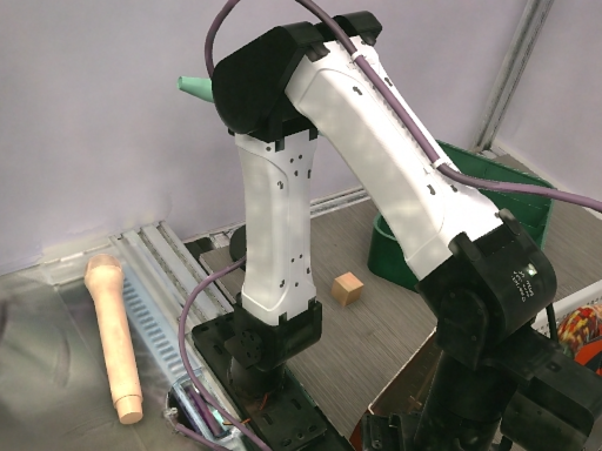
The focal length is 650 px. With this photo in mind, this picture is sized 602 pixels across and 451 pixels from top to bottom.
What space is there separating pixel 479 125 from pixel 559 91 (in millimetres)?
180

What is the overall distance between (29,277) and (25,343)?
0.11 meters

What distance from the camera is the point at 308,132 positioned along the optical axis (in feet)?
1.85

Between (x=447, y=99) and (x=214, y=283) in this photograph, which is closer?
(x=214, y=283)

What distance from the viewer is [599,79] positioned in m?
1.15

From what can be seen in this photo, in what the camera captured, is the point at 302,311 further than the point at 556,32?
No

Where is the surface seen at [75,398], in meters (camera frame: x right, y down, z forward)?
(-0.250, 0.192, 0.717)

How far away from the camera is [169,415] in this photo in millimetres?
728

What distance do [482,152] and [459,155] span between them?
231 mm

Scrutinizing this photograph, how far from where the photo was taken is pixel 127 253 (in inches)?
35.48

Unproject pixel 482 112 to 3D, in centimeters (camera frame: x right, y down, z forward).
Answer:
(37.4, -23.3, 133.0)

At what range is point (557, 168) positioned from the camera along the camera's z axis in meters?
1.26

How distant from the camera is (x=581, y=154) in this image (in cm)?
121.3

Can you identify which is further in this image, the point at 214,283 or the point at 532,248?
the point at 214,283

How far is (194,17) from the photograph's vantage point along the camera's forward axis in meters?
0.79

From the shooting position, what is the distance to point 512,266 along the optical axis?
431 millimetres

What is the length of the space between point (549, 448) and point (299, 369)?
41.6 cm
